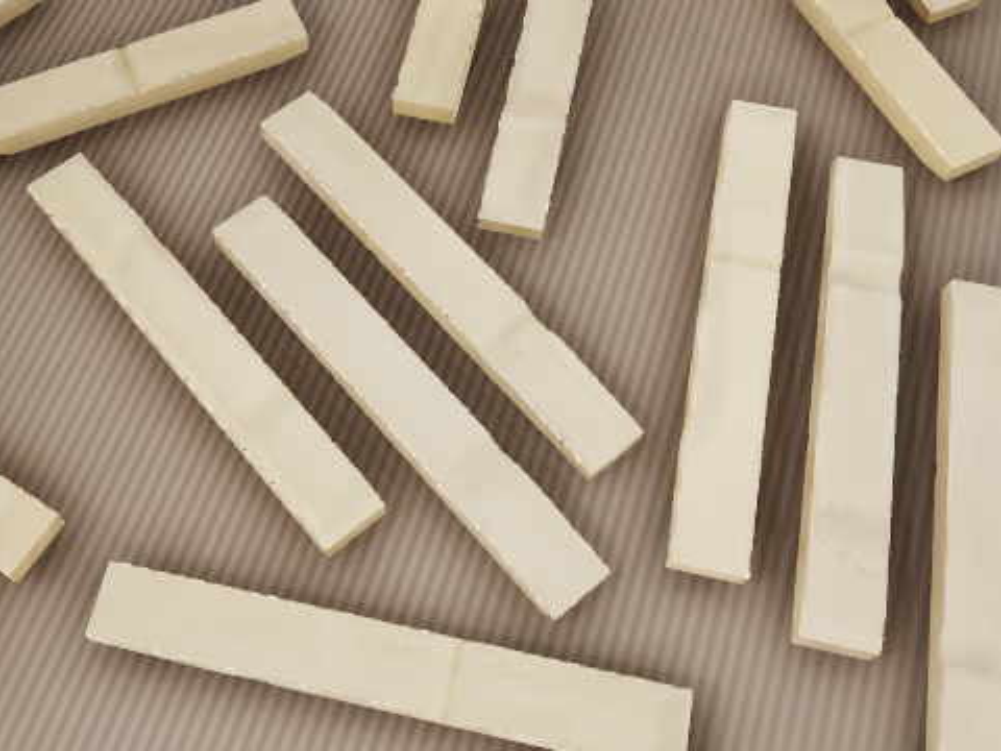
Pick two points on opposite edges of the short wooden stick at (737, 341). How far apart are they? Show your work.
Real size ≈ 1.1 cm
Opposite edges: (694, 337), (773, 345)
Size in pixels = √((773 − 694)² + (345 − 337)²) = 79 px
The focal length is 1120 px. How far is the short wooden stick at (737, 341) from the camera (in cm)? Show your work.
Distance from the camera = focal length × real size ÷ size in pixels = 1120 × 1.1 ÷ 79 = 15.6 cm
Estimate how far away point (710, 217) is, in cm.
16.8
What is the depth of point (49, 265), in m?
0.168
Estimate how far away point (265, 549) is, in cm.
14.9
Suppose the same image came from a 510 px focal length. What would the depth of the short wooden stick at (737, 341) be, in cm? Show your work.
Distance from the camera = focal length × real size ÷ size in pixels = 510 × 1.1 ÷ 79 = 7.1 cm
